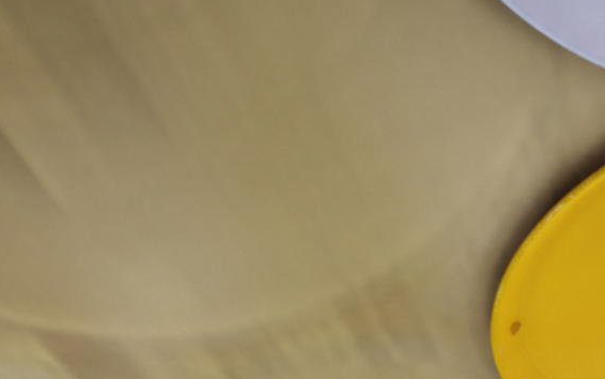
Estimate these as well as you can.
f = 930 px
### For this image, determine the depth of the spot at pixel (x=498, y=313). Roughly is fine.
Roughly 31 centimeters.

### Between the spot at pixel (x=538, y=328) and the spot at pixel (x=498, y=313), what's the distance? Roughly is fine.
Roughly 3 centimeters.

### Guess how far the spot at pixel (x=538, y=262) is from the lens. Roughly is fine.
Roughly 31 centimeters.

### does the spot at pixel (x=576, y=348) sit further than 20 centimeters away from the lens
Yes.

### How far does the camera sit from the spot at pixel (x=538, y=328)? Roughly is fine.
Roughly 33 centimeters.

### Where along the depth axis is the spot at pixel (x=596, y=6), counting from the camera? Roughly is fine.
Roughly 24 centimeters.

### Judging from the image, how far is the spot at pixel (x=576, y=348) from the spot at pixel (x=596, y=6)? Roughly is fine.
Roughly 14 centimeters.

